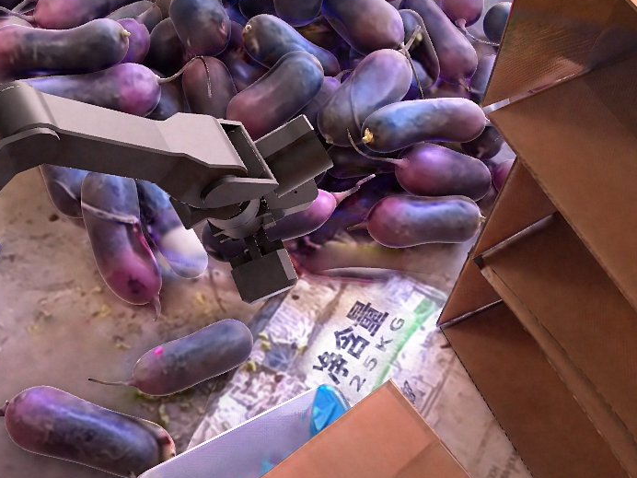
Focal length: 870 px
> Work out how far the purple vegetable near (52,408) is from the camera's viewpoint.
[A] 1496 mm [B] 905 mm [C] 2472 mm
B
> Work out how far the point at (147,153) is from the camera's viewpoint.
[A] 672 mm [B] 344 mm [C] 1312 mm [D] 176 mm
A
> Work out how far the point at (362,11) is from the camera's viewpoint.
[A] 2262 mm [B] 1113 mm
B
> Work out how far the point at (611,424) is from the camera's viewpoint.
[A] 363 mm [B] 777 mm
B
> Work out how far the point at (590,141) is from the camera's viewpoint.
[A] 688 mm [B] 1220 mm [C] 3837 mm [D] 2164 mm
A
> Work out how far the point at (611,55) is from the camera's viewpoint.
[A] 383 mm [B] 1400 mm [C] 732 mm [D] 2677 mm
C
> Can you tell if the point at (287,236) is more than 2000 mm away from the camera?
[A] No [B] Yes
A
> Give me the direct distance from the purple vegetable near (52,408) to the point at (590,141).
[A] 379 mm [B] 594 mm
B
